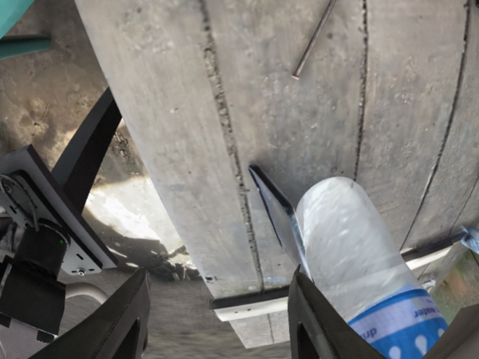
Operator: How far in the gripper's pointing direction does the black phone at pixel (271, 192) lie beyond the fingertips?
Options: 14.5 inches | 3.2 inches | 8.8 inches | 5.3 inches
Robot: 5.3 inches
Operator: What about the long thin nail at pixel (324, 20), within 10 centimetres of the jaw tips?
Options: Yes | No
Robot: No
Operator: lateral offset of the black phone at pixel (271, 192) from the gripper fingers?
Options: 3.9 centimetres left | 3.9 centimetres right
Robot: 3.9 centimetres right
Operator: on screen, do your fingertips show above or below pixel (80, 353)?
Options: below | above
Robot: above
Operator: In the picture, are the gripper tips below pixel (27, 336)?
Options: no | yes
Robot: no
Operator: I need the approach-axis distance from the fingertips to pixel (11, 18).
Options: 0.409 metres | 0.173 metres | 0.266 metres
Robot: 0.266 metres
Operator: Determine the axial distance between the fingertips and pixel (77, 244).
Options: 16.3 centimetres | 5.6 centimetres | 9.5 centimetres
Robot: 16.3 centimetres
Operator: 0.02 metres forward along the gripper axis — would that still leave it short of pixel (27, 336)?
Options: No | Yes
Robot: No
